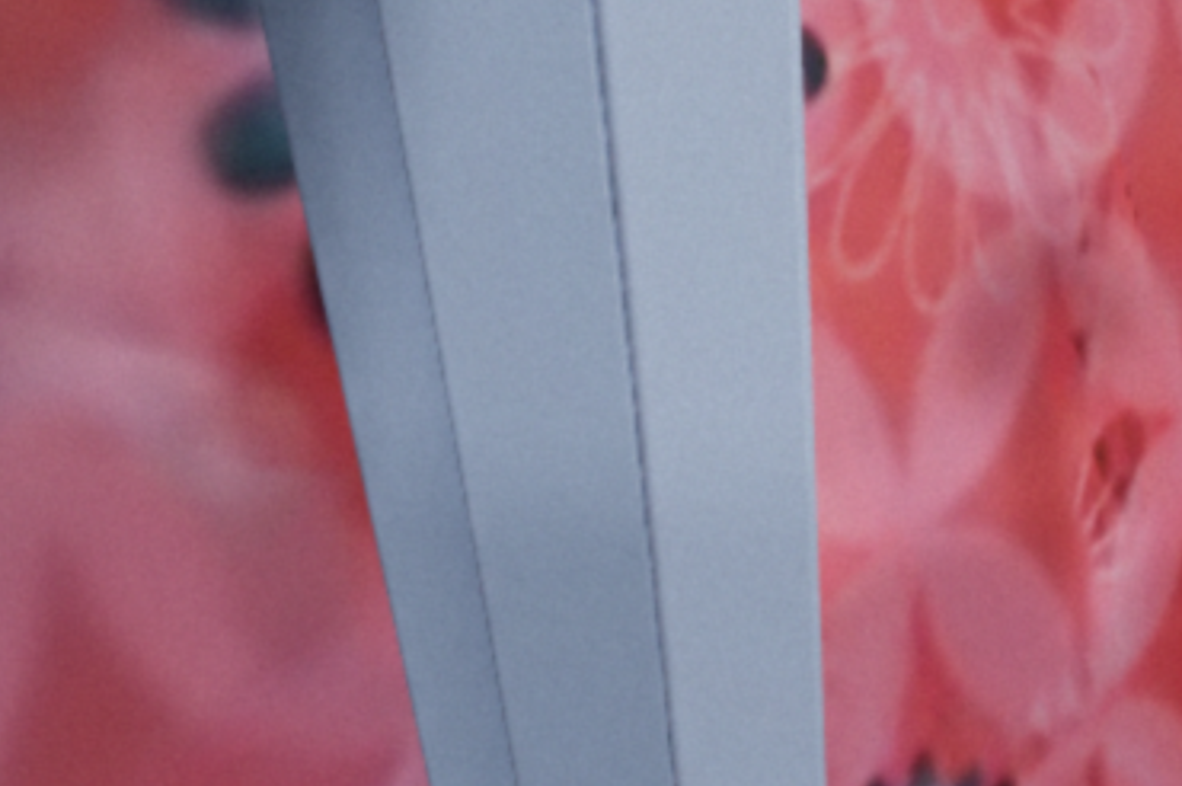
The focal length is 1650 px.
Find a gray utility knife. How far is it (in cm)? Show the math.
Location: (563, 327)
Edge pixels: (319, 286), (807, 267)
Size in pixels = √((807 - 319)² + (286 - 267)²) = 488 px
Real size ≈ 1.0 cm
Depth = focal length × real size / size in pixels = 1650 × 1.0 / 488 = 3.4 cm
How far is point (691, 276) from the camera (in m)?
0.034
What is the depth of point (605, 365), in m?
0.035
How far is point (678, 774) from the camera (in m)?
0.042
